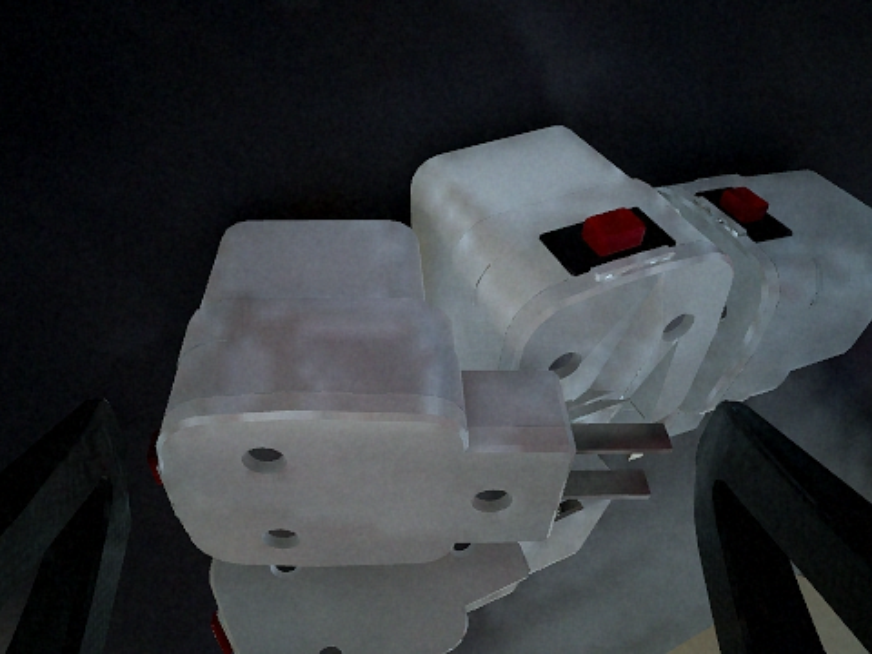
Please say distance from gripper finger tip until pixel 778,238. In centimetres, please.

9.0

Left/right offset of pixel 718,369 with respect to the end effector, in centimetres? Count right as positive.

6.8

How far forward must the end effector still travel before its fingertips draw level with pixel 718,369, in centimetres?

3.3

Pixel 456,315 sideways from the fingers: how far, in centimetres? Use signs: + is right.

0.9

